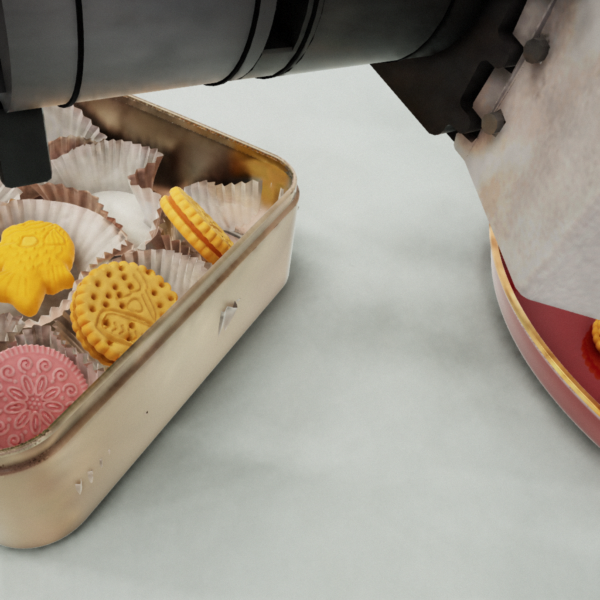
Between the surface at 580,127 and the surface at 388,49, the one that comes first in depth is the surface at 580,127.
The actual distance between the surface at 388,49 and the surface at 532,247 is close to 2.2 in.
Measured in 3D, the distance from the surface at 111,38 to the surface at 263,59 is 1.4 in.
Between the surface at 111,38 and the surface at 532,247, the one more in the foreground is the surface at 111,38.
